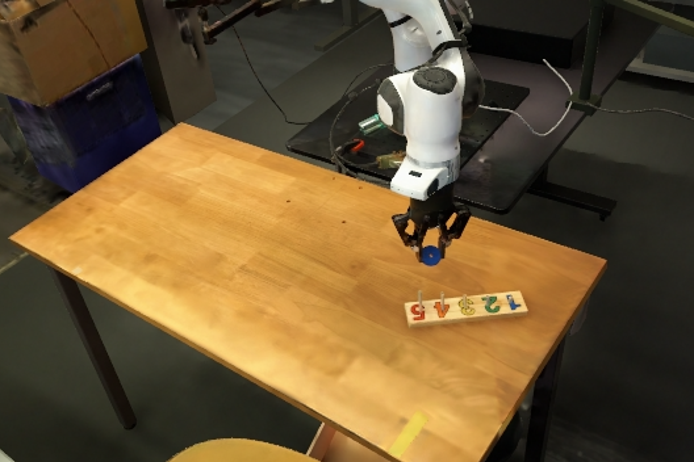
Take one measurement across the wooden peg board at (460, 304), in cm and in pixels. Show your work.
Real span ≈ 21.8 cm
Opposite edges: (405, 310), (523, 298)
Apparent span = √((523 − 405)² + (310 − 298)²) = 119 px
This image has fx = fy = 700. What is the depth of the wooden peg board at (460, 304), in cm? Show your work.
Depth = focal length × real span / apparent span = 700 × 21.8 / 119 = 128.2 cm
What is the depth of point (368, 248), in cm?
148.0
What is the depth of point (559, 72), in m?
1.94
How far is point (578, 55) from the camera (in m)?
1.97
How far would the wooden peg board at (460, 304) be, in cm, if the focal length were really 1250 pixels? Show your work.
Depth = focal length × real span / apparent span = 1250 × 21.8 / 119 = 229.0 cm
